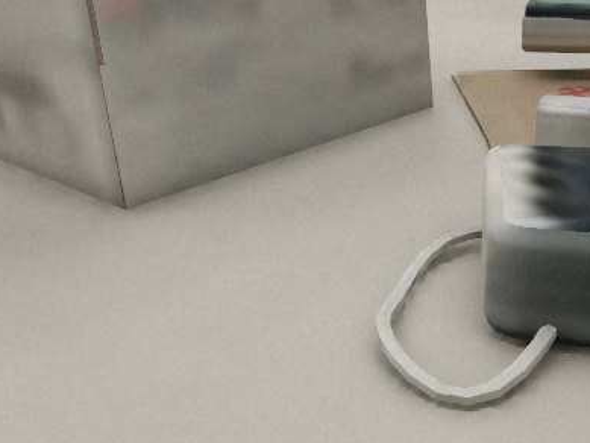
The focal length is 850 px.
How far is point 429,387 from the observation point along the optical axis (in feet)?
0.758

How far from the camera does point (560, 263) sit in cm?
24.4

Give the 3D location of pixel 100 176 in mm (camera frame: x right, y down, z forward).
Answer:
(-87, -20, 375)

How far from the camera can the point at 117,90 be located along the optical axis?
351 millimetres

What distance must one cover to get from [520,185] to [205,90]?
16.3 cm

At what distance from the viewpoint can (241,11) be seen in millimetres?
390

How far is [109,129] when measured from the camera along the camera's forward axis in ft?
1.162

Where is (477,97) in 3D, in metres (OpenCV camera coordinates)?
(0.111, -0.076, 0.521)

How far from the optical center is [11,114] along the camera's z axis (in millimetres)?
416

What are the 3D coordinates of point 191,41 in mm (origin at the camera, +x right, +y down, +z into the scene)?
(-46, -80, 373)

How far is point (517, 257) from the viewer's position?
9.75 inches

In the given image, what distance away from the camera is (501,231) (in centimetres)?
25.0

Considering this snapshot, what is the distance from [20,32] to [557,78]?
34.8 centimetres

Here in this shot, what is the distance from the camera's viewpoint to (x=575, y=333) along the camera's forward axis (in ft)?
0.823

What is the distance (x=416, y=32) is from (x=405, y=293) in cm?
25.0

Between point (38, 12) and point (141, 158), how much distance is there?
77 millimetres

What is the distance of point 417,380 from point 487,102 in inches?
12.20

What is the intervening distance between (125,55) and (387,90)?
7.20 inches
